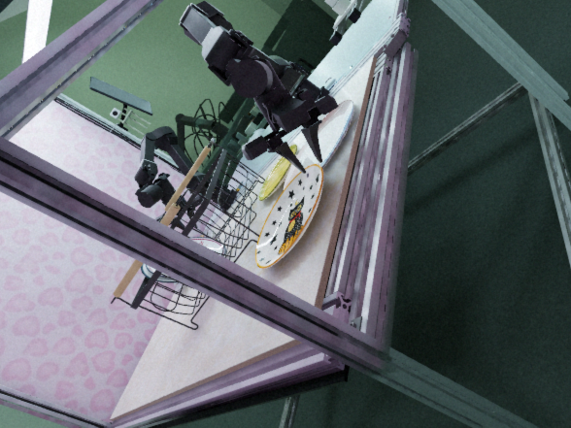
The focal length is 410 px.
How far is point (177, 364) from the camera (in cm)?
93.6
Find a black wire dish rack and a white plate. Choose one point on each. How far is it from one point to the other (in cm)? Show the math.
Black wire dish rack: pixel (170, 209), depth ≈ 80.4 cm
White plate: pixel (279, 221), depth ≈ 82.0 cm
Difference across the image ≈ 21.4 cm
Depth difference = 82.0 − 80.4 = 1.6 cm
Distance = √(difference across the image² + depth difference²) = √(21.4² + 1.6²) = 21.5 cm
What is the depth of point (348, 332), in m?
0.441
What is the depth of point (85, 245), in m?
1.511
